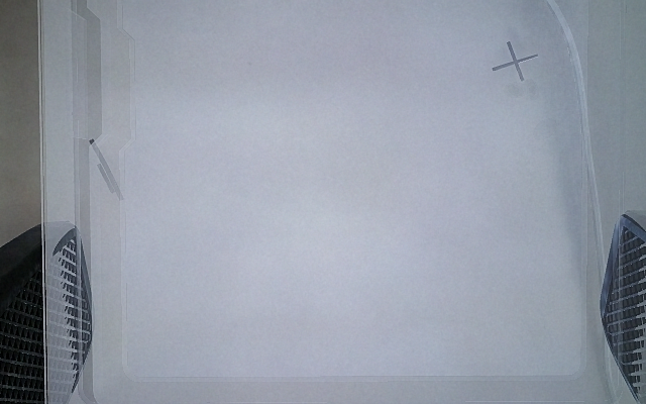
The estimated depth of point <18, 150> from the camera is 17.3 centimetres.
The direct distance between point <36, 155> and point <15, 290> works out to 8.0 centimetres.
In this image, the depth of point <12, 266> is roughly 10.5 centimetres.
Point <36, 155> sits 17.4 centimetres from the camera.
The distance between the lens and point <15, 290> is 10.2 centimetres.
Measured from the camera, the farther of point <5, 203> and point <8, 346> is point <5, 203>.
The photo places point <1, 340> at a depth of 9.9 centimetres.
